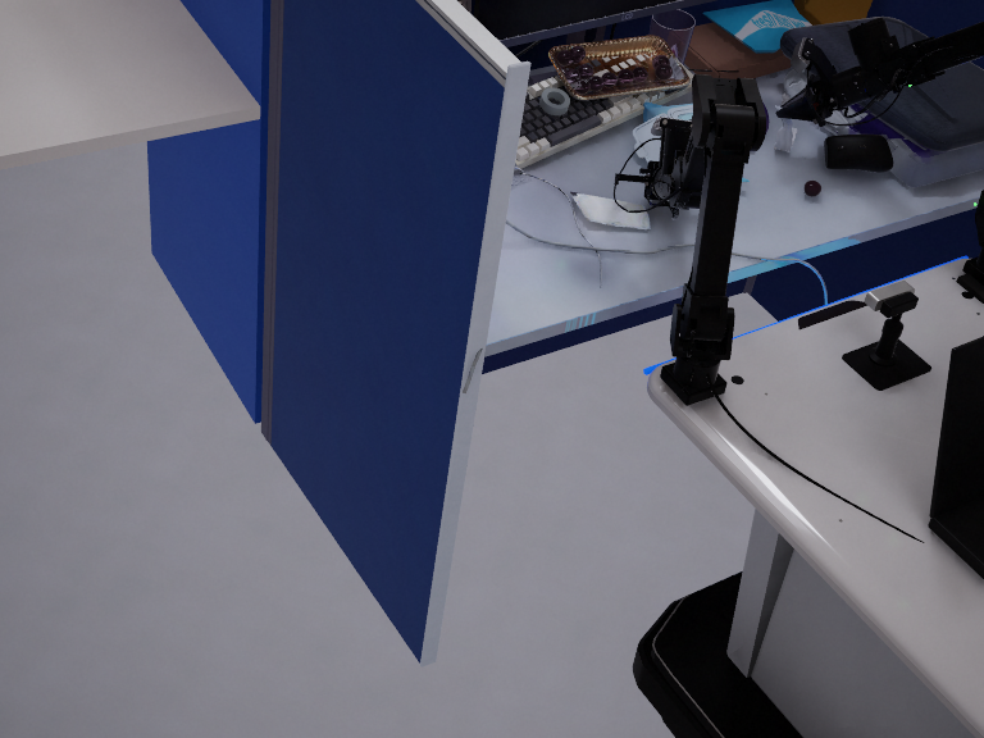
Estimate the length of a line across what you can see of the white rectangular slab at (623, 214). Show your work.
Real span ≈ 11.7 cm
Edge pixels: (578, 206), (649, 219)
Span in pixels = √((649 - 578)² + (219 - 206)²) = 72 px
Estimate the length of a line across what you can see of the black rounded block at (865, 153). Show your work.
Real span ≈ 11.3 cm
Edge pixels: (825, 153), (891, 153)
Span in pixels = 891 - 825 = 66 px
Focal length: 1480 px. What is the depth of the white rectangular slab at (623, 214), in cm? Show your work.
Distance from the camera = focal length × real span / span in pixels = 1480 × 11.7 / 72 = 240.5 cm
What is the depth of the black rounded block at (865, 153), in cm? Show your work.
Distance from the camera = focal length × real span / span in pixels = 1480 × 11.3 / 66 = 253.4 cm
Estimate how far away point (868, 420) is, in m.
2.080
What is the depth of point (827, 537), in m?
1.902
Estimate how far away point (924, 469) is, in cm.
201.5
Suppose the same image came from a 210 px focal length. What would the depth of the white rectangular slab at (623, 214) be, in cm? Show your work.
Distance from the camera = focal length × real span / span in pixels = 210 × 11.7 / 72 = 34.1 cm
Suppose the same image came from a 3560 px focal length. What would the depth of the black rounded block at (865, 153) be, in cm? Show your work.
Distance from the camera = focal length × real span / span in pixels = 3560 × 11.3 / 66 = 609.5 cm
